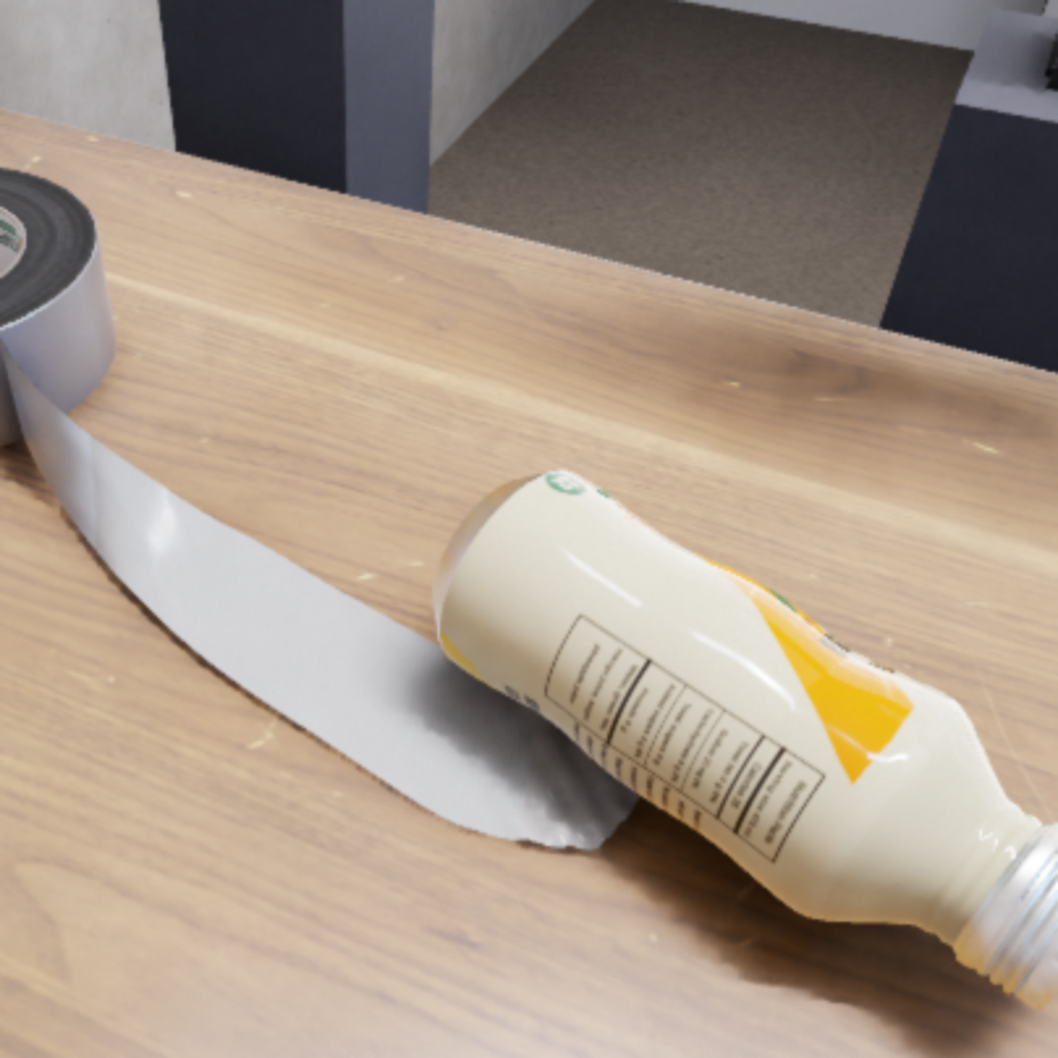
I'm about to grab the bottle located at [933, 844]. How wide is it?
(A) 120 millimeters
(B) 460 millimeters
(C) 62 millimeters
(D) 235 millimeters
C
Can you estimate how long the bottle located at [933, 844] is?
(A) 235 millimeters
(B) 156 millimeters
B
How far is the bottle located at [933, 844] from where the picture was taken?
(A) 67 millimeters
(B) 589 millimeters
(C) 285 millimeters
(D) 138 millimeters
C
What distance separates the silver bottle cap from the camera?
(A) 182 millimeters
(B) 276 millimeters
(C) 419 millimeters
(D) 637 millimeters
B
